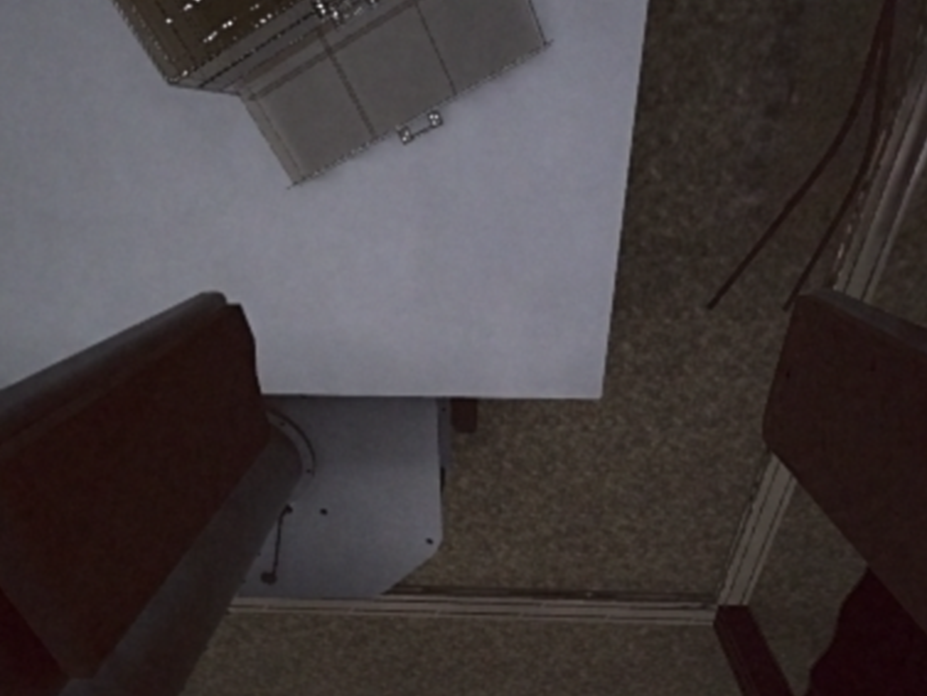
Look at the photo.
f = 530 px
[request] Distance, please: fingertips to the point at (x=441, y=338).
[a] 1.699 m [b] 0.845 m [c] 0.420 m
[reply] [c] 0.420 m
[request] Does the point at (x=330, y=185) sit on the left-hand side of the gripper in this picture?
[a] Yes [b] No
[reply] [a] Yes
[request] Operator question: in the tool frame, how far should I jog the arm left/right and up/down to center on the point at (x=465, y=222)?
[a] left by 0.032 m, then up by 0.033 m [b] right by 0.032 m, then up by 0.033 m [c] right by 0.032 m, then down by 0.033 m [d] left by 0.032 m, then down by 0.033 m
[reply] [d] left by 0.032 m, then down by 0.033 m
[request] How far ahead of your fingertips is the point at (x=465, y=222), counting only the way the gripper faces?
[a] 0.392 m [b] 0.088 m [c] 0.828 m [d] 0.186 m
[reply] [a] 0.392 m
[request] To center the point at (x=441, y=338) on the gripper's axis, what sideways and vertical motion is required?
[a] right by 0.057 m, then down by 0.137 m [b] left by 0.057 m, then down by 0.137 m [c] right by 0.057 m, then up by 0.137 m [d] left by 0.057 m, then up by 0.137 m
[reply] [b] left by 0.057 m, then down by 0.137 m
